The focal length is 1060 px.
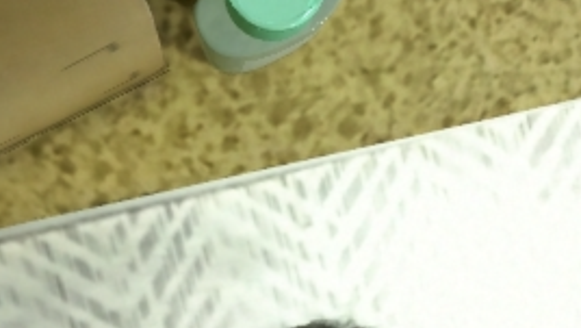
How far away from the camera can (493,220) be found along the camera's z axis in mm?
350

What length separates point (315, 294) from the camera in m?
0.346

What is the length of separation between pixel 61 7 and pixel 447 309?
0.200 m

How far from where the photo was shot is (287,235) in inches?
13.58

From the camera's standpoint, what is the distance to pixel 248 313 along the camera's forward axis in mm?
344

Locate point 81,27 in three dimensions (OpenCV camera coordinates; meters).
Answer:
(-0.040, -0.027, 0.211)

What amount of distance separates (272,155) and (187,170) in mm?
27

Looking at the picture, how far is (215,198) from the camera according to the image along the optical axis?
343 mm

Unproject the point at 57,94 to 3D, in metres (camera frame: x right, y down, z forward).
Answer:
(-0.059, -0.018, 0.277)

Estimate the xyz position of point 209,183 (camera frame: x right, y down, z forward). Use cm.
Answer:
(-2.6, 0.6, 34.3)

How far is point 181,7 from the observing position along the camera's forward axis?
1.126 feet

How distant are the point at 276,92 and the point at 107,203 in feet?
0.209

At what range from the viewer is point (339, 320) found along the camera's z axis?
1.138 ft

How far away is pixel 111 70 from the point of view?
0.936 feet

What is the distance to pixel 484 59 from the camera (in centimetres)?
35.1

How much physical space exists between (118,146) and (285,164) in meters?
0.053
